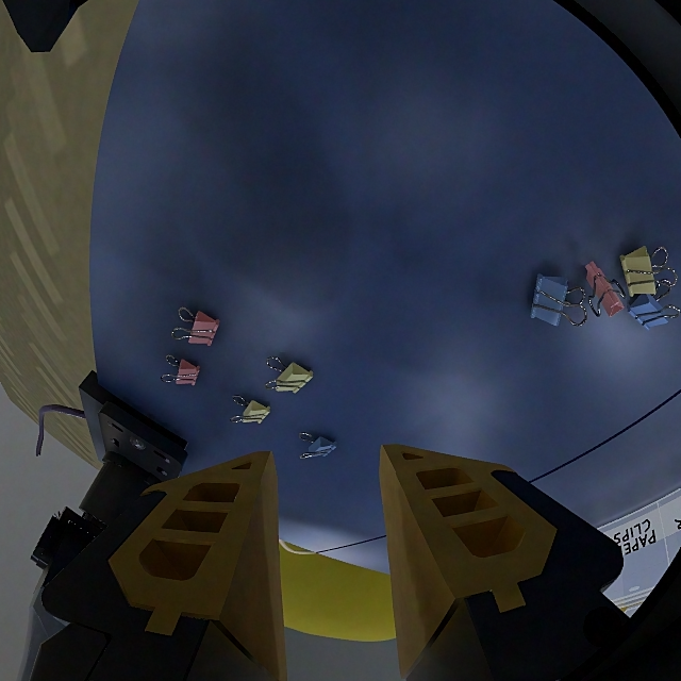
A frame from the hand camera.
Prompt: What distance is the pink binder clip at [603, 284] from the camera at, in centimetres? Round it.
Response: 7

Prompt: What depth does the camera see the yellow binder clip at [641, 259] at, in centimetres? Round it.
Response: 7

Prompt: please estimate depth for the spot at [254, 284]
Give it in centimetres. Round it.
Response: 12

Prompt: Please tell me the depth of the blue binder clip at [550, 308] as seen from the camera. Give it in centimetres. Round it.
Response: 9

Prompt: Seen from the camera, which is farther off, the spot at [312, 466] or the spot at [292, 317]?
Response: spot at [312, 466]

